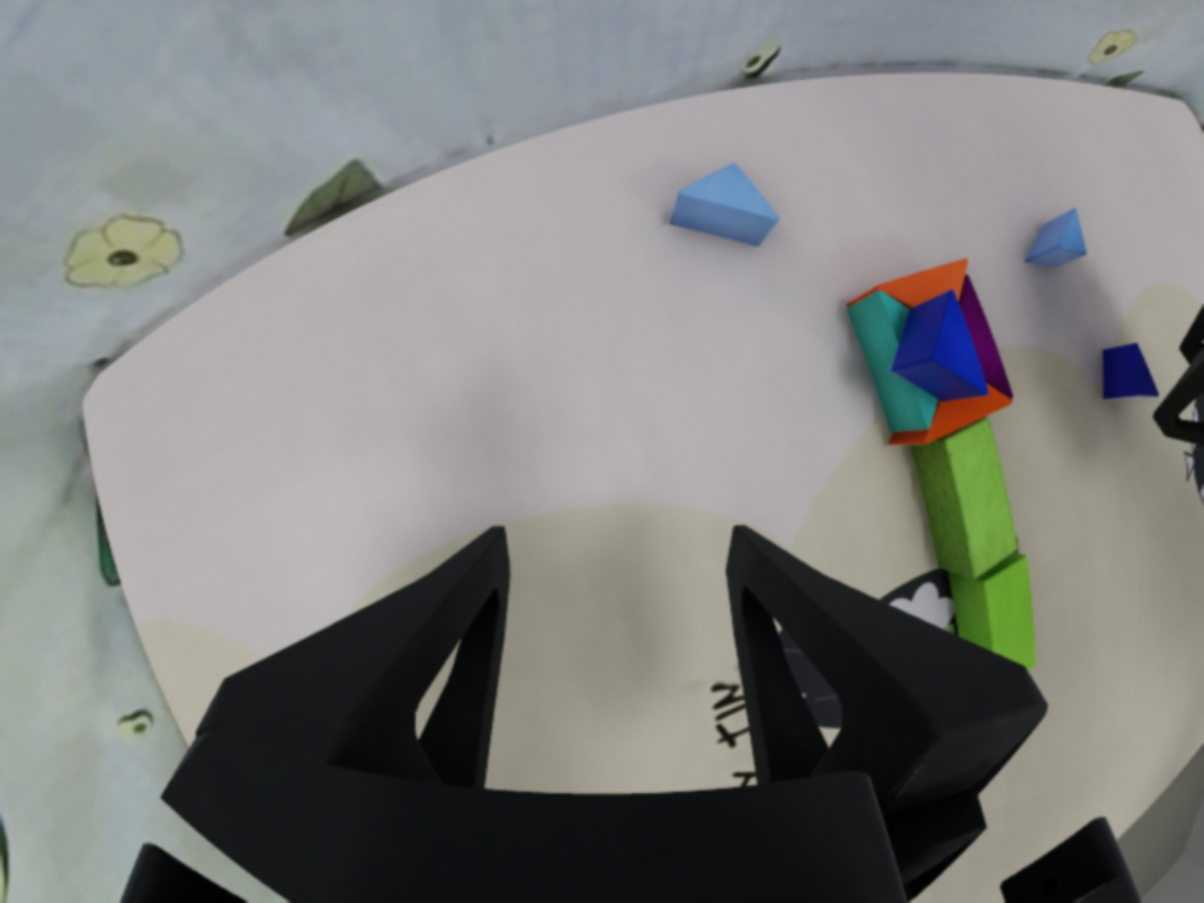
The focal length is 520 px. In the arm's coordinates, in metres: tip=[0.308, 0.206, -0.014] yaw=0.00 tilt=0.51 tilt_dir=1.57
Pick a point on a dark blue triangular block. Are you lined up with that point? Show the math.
Dark blue triangular block: pixel (953, 373)
Where the gripper would land: (611, 510)
Offset right in the image: about 0.110 m
Offset up in the image: about 0.048 m
Image right, in the arm's axes = (cos(yaw), sin(yaw)) = (cos(0.00), sin(0.00)) = (1.000, 0.000)
Image up, in the arm's axes = (-sin(yaw), cos(yaw)) = (0.000, 1.000)
Move = offset right * image right + offset up * image up = 0.110 * (1.000, 0.000) + 0.048 * (0.000, 1.000) = (0.110, 0.048) m
Target = tip + move = (0.308, 0.206) + (0.110, 0.048) = (0.418, 0.254) m
Length of the move = sqrt(0.110^2 + 0.048^2) = 0.120 m
Lined up (within 0.02 m)? 0.120 >= 0.02, so no
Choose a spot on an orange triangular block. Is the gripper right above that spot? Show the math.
Orange triangular block: pixel (921, 286)
Where the gripper would land: (611, 510)
Offset right in the image: about 0.120 m
Offset up in the image: about 0.087 m
Image right, in the arm's axes = (cos(yaw), sin(yaw)) = (cos(0.00), sin(0.00)) = (1.000, 0.000)
Image up, in the arm's axes = (-sin(yaw), cos(yaw)) = (0.000, 1.000)
Move = offset right * image right + offset up * image up = 0.120 * (1.000, 0.000) + 0.087 * (0.000, 1.000) = (0.120, 0.087) m
Target = tip + move = (0.308, 0.206) + (0.120, 0.087) = (0.428, 0.293) m
Length of the move = sqrt(0.120^2 + 0.087^2) = 0.148 m
Lined up (within 0.02 m)? 0.148 >= 0.02, so no
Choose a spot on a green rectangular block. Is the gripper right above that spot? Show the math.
Green rectangular block: pixel (966, 471)
Where the gripper would land: (611, 510)
Offset right in the image: about 0.139 m
Offset up in the image: about 0.015 m
Image right, in the arm's axes = (cos(yaw), sin(yaw)) = (cos(0.00), sin(0.00)) = (1.000, 0.000)
Image up, in the arm's axes = (-sin(yaw), cos(yaw)) = (0.000, 1.000)
Move = offset right * image right + offset up * image up = 0.139 * (1.000, 0.000) + 0.015 * (0.000, 1.000) = (0.139, 0.015) m
Target = tip + move = (0.308, 0.206) + (0.139, 0.015) = (0.447, 0.221) m
Length of the move = sqrt(0.139^2 + 0.015^2) = 0.140 m
Lined up (within 0.02 m)? 0.140 >= 0.02, so no
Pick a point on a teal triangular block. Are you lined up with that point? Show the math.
Teal triangular block: pixel (877, 337)
Where the gripper would land: (611, 510)
Offset right in the image: about 0.104 m
Offset up in the image: about 0.067 m
Image right, in the arm's axes = (cos(yaw), sin(yaw)) = (cos(0.00), sin(0.00)) = (1.000, 0.000)
Image up, in the arm's axes = (-sin(yaw), cos(yaw)) = (0.000, 1.000)
Move = offset right * image right + offset up * image up = 0.104 * (1.000, 0.000) + 0.067 * (0.000, 1.000) = (0.104, 0.067) m
Target = tip + move = (0.308, 0.206) + (0.104, 0.067) = (0.412, 0.273) m
Length of the move = sqrt(0.104^2 + 0.067^2) = 0.124 m
Lined up (within 0.02 m)? 0.124 >= 0.02, so no
